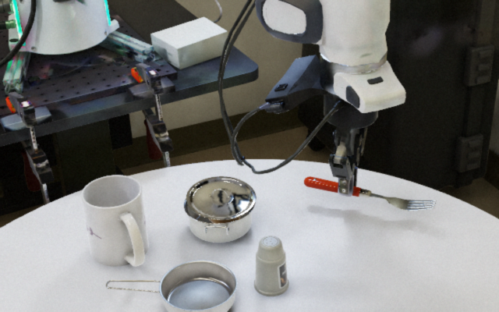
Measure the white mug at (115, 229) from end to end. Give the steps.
True size ≈ 12.5 cm
Opposite edges: (109, 175), (120, 265)
Size in the image = √((120 - 109)² + (265 - 175)²) = 91 px
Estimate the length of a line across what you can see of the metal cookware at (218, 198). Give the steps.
True size ≈ 9.9 cm
Opposite edges: (186, 198), (256, 198)
Size in the image = 256 - 186 = 70 px
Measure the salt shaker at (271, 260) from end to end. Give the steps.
True size ≈ 7.9 cm
Opposite edges: (271, 235), (271, 296)
Size in the image = 296 - 235 = 61 px
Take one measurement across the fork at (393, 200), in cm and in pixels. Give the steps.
True size ≈ 11.9 cm
Opposite edges: (352, 193), (434, 208)
Size in the image = √((434 - 352)² + (208 - 193)²) = 83 px
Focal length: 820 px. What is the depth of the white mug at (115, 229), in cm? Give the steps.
Distance = focal length × true size / size in the image = 820 × 12.5 / 91 = 112.6 cm
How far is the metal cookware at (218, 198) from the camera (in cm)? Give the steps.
Distance = focal length × true size / size in the image = 820 × 9.9 / 70 = 116.0 cm
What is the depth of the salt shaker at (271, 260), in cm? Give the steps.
Distance = focal length × true size / size in the image = 820 × 7.9 / 61 = 106.2 cm
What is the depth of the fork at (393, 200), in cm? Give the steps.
Distance = focal length × true size / size in the image = 820 × 11.9 / 83 = 117.6 cm
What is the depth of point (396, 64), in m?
2.170
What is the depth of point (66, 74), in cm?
136.5
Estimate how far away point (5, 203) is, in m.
2.492
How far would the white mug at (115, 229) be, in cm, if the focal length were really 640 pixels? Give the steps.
Distance = focal length × true size / size in the image = 640 × 12.5 / 91 = 87.9 cm
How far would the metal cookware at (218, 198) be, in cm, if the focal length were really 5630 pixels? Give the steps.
Distance = focal length × true size / size in the image = 5630 × 9.9 / 70 = 796.2 cm
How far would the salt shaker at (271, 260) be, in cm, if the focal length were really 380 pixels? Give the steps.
Distance = focal length × true size / size in the image = 380 × 7.9 / 61 = 49.2 cm
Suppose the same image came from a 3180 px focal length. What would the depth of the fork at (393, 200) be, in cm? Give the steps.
Distance = focal length × true size / size in the image = 3180 × 11.9 / 83 = 455.9 cm
